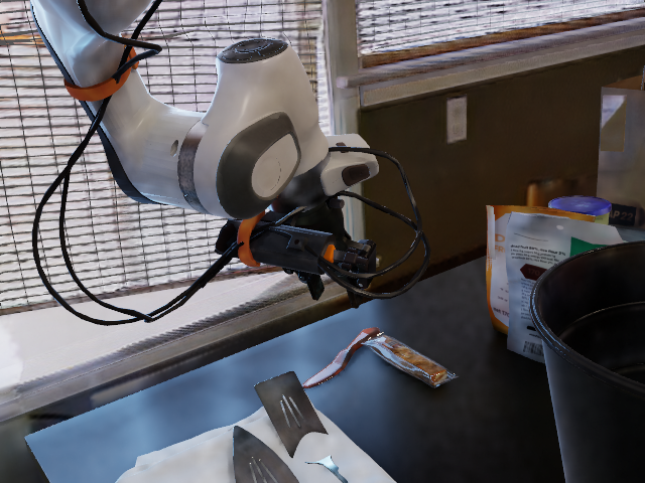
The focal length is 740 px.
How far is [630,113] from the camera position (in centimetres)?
128.9

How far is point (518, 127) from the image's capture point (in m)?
2.138

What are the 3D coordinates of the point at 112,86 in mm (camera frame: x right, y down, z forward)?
(-184, -136, 650)

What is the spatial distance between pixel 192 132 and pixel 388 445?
16.44 inches

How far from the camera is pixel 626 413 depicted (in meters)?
0.468

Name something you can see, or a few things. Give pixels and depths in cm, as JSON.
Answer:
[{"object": "small brown wrapped snack", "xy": [422, 369], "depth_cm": 94.8}, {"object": "metal slotted spatula", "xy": [241, 445], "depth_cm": 77.4}]

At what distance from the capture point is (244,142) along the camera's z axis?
656 mm

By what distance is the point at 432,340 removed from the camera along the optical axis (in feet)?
3.456

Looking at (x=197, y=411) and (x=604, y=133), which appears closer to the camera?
(x=197, y=411)

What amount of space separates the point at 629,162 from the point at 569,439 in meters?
0.907

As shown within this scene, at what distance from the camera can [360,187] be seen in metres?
1.831

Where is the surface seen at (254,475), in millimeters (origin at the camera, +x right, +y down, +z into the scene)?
(-71, 245, 775)

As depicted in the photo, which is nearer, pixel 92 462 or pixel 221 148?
pixel 221 148

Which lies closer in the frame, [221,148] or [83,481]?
[221,148]

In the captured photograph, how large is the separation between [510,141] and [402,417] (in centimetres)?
141.3

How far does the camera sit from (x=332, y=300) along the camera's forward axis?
1.896 m

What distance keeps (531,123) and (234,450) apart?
166.3 cm

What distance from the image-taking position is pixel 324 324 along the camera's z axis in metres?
1.120
